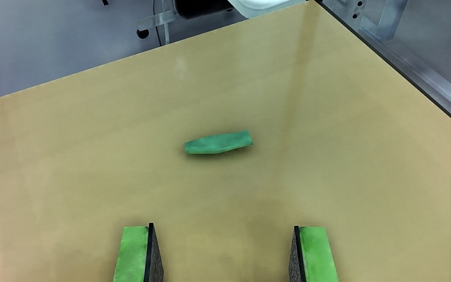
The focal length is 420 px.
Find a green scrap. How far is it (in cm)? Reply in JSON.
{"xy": [215, 141], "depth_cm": 15.4}
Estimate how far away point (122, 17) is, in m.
1.912
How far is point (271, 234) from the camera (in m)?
0.135
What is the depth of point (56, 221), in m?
0.137
